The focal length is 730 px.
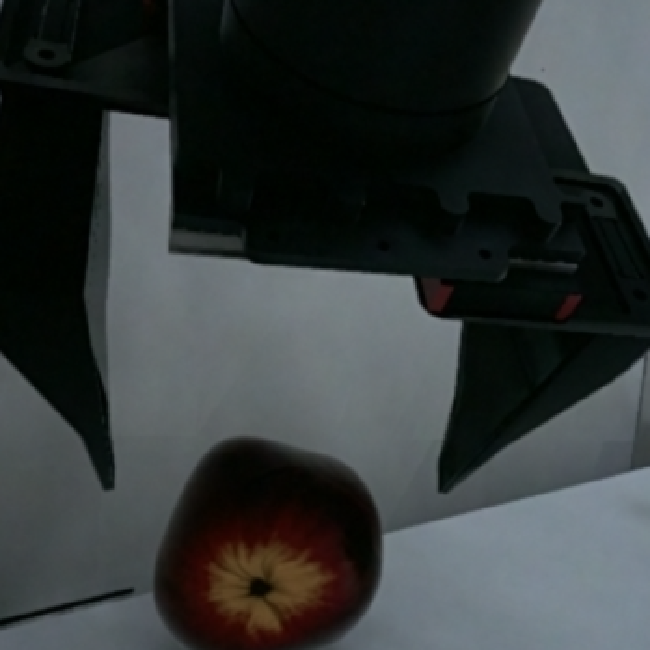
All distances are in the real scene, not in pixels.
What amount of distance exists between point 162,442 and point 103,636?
0.108 m

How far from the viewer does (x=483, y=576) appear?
0.301m

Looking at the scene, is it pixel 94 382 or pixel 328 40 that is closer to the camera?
pixel 328 40

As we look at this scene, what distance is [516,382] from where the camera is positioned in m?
0.182

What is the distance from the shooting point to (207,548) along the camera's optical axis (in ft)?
0.636

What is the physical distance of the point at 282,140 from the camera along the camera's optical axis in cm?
13.6

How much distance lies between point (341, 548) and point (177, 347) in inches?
6.25

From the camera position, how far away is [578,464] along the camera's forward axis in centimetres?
61.0

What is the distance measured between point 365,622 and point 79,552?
12.8 cm

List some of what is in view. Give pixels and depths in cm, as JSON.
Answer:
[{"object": "dark apple", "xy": [250, 576], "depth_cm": 19.2}]

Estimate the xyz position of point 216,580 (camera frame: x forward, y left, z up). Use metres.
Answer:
(0.193, 0.029, -0.068)

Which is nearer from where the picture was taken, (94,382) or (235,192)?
(235,192)

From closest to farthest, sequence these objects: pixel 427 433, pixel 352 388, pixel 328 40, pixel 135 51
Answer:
1. pixel 328 40
2. pixel 135 51
3. pixel 352 388
4. pixel 427 433

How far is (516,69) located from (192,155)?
41.5cm

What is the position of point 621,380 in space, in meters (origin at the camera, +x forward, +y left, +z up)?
(0.653, -0.269, -0.051)

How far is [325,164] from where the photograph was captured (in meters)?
0.135

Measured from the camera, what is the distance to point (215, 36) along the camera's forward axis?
15.0cm

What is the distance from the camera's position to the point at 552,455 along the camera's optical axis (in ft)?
1.892
